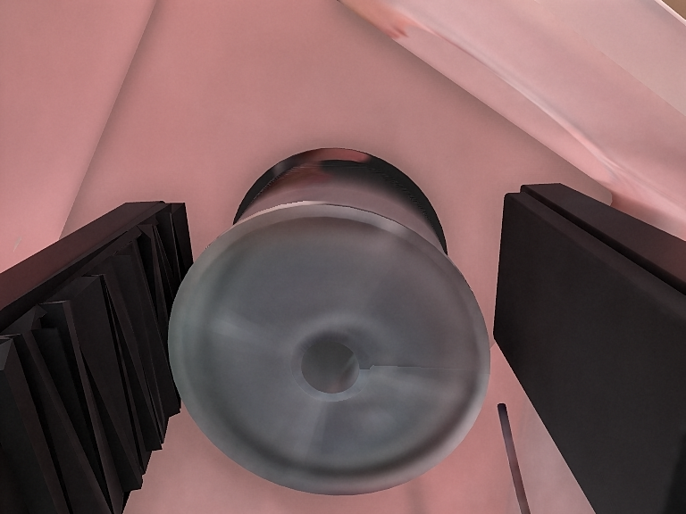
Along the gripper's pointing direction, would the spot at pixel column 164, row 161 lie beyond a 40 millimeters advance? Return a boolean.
false
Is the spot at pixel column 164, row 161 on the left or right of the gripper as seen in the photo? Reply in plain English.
Left for the spot at pixel column 164, row 161.
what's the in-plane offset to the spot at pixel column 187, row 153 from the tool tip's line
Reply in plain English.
You'd go 32 millimeters to the left and 17 millimeters up.
